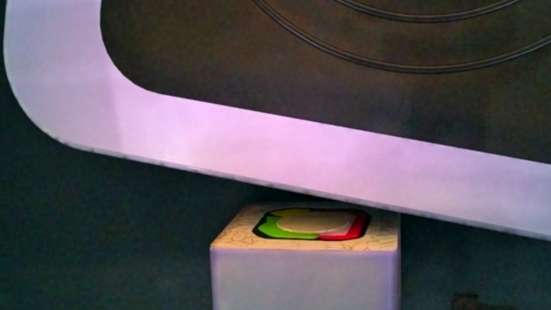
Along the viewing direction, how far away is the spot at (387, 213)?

16.3cm

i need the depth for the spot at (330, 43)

13.6cm

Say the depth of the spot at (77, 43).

14.5cm

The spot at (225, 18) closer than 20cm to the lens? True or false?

true

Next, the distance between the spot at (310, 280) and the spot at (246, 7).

5.4cm

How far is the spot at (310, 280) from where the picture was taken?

14.1cm

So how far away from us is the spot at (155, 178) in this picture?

18.4cm

